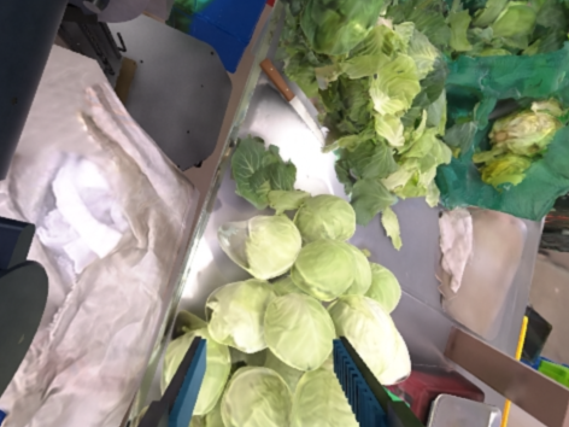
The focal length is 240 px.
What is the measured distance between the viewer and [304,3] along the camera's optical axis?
1.518 ft

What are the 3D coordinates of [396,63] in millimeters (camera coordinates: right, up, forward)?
(228, 321, 496)

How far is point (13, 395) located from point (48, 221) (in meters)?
0.28

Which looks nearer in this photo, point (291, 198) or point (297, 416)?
point (297, 416)

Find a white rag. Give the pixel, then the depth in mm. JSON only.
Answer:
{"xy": [446, 263], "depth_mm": 819}

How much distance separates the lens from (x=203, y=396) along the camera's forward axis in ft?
1.36

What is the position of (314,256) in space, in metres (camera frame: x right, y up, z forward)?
(0.046, -0.069, 0.446)

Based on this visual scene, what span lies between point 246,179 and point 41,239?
1.309 ft

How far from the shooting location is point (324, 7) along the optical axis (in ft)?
1.31

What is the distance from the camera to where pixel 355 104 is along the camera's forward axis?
0.53 metres

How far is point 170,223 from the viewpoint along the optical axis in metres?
0.54

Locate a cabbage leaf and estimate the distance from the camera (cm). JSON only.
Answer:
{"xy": [322, 12], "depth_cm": 40.5}

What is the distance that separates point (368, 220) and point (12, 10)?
69.8cm

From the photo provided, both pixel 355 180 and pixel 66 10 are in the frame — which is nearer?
pixel 66 10

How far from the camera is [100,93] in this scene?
40.1cm

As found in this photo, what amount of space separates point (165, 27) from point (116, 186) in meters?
0.73

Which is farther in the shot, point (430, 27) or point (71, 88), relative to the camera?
point (430, 27)

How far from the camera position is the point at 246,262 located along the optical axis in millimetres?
442

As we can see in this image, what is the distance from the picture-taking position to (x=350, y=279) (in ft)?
1.50
